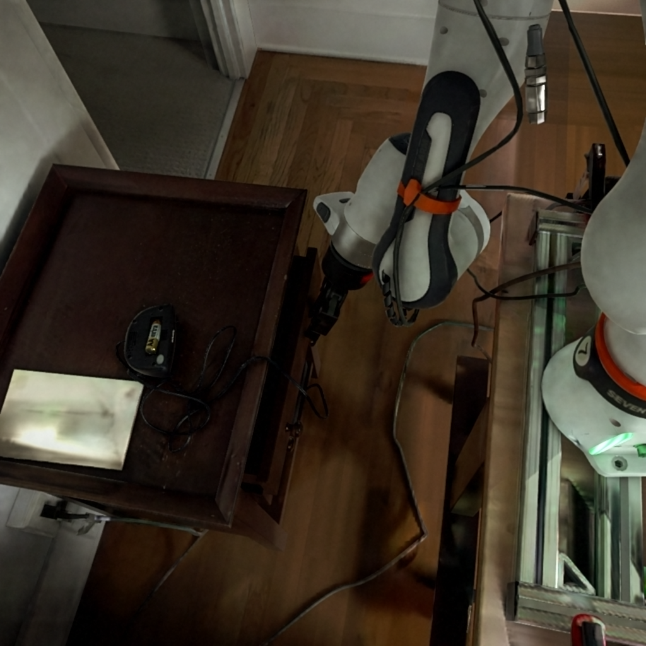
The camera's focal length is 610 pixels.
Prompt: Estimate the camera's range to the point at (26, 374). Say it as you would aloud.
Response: eight hundred fifty-seven millimetres

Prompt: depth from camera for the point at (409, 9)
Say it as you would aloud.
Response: one thousand eight hundred millimetres

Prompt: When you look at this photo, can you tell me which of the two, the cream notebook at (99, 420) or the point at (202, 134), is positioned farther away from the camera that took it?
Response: the point at (202, 134)

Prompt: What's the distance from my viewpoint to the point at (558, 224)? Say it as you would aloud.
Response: eight hundred three millimetres

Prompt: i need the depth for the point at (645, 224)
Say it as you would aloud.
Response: three hundred fifty-nine millimetres

